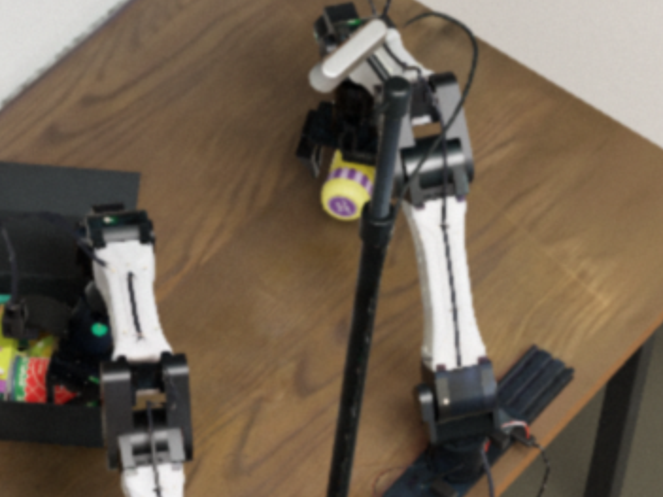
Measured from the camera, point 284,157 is 13 feet away.
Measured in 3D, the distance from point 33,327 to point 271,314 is 1 foot.
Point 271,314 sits 12 feet from the camera.
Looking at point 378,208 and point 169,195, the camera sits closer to point 378,208.
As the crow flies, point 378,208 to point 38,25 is 4 feet.
